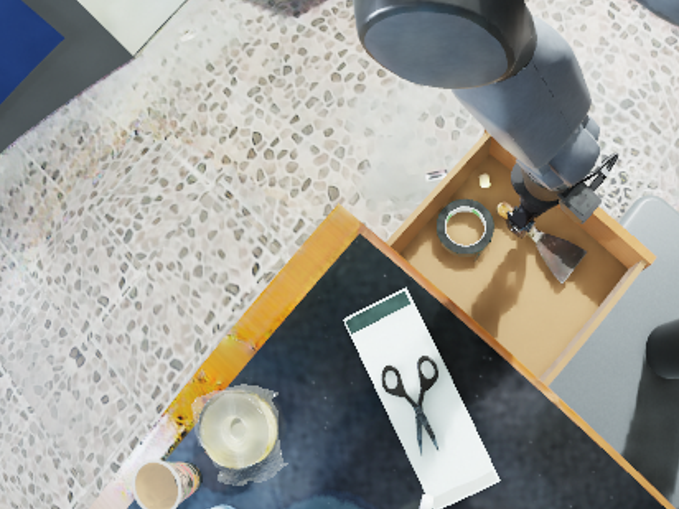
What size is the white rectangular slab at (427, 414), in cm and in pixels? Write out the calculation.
Real size ≈ 29.7 cm
Endpoints: (375, 303), (467, 497)
Apparent size = √((467 - 375)² + (497 - 303)²) = 215 px
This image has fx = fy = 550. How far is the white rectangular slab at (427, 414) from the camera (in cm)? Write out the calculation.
Distance from the camera = focal length × real size / apparent size = 550 × 29.7 / 215 = 76.0 cm
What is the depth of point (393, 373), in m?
0.75
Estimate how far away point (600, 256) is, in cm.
87.7
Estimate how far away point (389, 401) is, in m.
0.75
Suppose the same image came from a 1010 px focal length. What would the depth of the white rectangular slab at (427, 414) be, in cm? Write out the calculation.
Distance from the camera = focal length × real size / apparent size = 1010 × 29.7 / 215 = 139.5 cm
